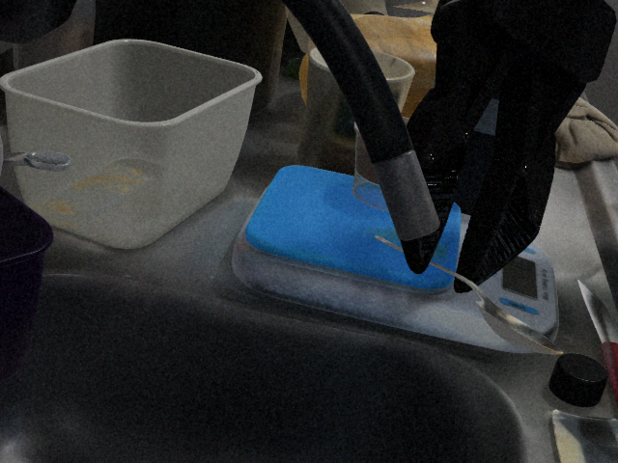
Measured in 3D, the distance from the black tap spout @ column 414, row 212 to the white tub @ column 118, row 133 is 23.0 cm.
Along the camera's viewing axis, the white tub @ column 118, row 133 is 57.5 cm out.
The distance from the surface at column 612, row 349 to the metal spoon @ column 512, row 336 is 21.3 cm.
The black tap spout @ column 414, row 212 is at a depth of 41.9 cm.
